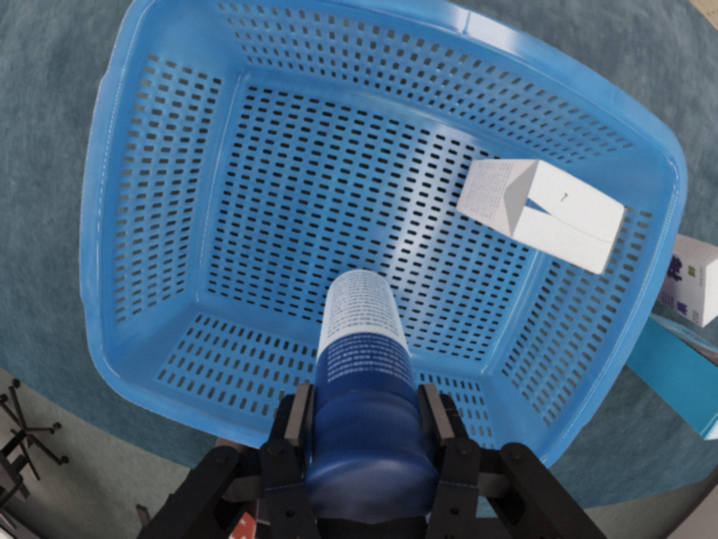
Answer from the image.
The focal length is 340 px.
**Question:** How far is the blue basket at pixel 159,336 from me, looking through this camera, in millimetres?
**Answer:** 227mm

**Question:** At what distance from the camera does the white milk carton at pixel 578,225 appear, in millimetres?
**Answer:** 147mm

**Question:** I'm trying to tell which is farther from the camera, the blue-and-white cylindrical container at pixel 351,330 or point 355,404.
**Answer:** the blue-and-white cylindrical container at pixel 351,330

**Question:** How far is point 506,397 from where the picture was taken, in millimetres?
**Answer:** 264mm

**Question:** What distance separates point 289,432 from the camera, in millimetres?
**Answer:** 114mm

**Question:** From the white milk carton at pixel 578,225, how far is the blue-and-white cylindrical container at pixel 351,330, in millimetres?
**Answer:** 125mm

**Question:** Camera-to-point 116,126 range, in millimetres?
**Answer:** 139mm

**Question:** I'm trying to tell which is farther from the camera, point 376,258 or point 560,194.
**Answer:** point 376,258

